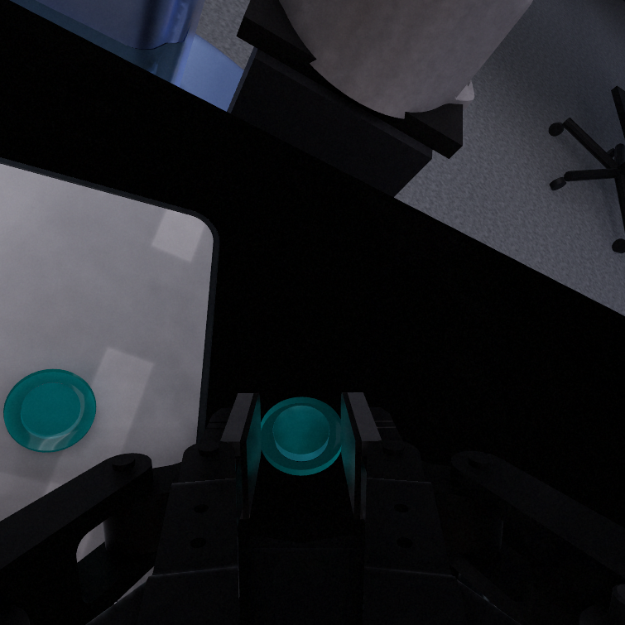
Q1. Estimate how far from the lens the teal token at pixel column 31, row 407 is. Reply in plain English.
A1. The teal token at pixel column 31, row 407 sits 0.16 m from the camera.

Q2. What depth does the camera see the spot at pixel column 179, row 290 at? Reply in plain English.
A2. By my estimate, the spot at pixel column 179, row 290 is 0.21 m from the camera.

Q3. How far into the scene is the spot at pixel column 471, row 70, counting from the camera? Reply in plain English.
A3. The camera is separated from the spot at pixel column 471, row 70 by 0.34 m.

Q4. Ranking the spot at pixel column 448, row 585 and the spot at pixel column 50, row 478 by distance from the camera, which comes out farther? Reply in plain English.
A4. Of the spot at pixel column 448, row 585 and the spot at pixel column 50, row 478, the one with the larger depth is the spot at pixel column 50, row 478.

Q5. camera to the spot at pixel column 36, row 295 distance pls
Reply in plain English.
A5. From the lens, the spot at pixel column 36, row 295 is about 0.18 m away.

Q6. the spot at pixel column 389, row 122 further than 0.7 m from cam
A6. No

Q7. The spot at pixel column 584, row 603 — depth? Reply in plain English.
A7. The spot at pixel column 584, row 603 appears at a camera distance of 0.08 m.

